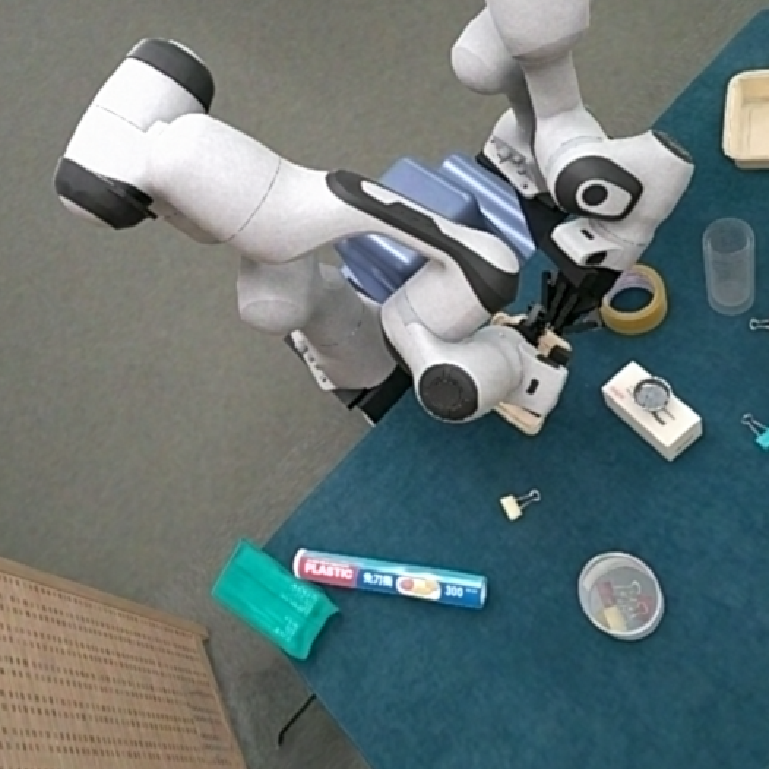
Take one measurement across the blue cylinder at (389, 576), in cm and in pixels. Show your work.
Real size ≈ 29.3 cm
Edges: (295, 561), (486, 593)
Size in pixels = √((486 − 295)² + (593 − 561)²) = 194 px
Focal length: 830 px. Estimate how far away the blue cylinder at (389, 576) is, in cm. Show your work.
Depth = focal length × real size / size in pixels = 830 × 29.3 / 194 = 125.4 cm
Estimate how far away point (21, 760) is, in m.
1.26
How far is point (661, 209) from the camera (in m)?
1.07
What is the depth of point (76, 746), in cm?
140.1
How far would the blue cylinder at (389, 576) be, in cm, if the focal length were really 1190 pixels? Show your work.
Depth = focal length × real size / size in pixels = 1190 × 29.3 / 194 = 179.7 cm
